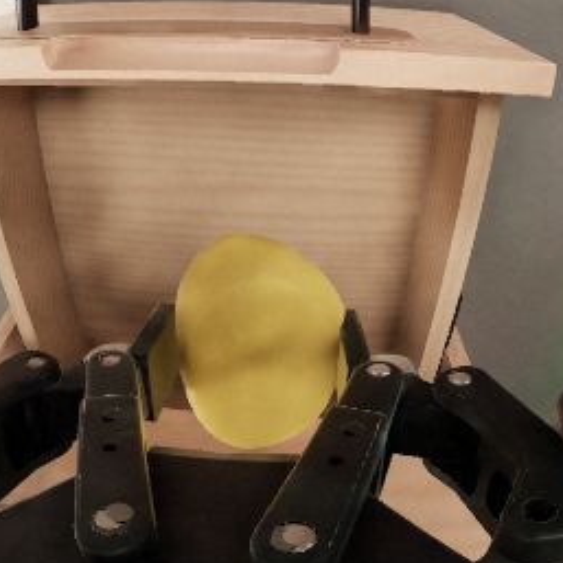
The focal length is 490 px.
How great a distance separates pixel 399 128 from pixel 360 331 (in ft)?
0.610

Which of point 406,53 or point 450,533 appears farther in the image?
point 450,533

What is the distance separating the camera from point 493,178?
0.371 m

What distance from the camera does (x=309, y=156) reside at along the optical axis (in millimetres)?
298

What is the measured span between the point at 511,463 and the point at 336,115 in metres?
0.239

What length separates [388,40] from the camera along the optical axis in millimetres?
176

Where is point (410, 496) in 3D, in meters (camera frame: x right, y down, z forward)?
(0.066, 0.121, 0.249)

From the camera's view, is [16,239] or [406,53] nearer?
[406,53]

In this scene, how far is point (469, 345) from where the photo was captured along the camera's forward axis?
1.647 feet

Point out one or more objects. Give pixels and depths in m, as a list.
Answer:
- yellow lemon (277,338): 0.139 m

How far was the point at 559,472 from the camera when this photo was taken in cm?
7.5

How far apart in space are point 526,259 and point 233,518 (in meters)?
0.427

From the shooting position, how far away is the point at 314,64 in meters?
0.177

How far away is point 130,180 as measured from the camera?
1.025 feet

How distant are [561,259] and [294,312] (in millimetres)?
397

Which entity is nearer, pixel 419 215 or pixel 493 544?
pixel 493 544

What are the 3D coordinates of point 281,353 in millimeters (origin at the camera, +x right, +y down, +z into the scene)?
(0, 21, 142)

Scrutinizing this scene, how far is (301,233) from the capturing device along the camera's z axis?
0.334 m
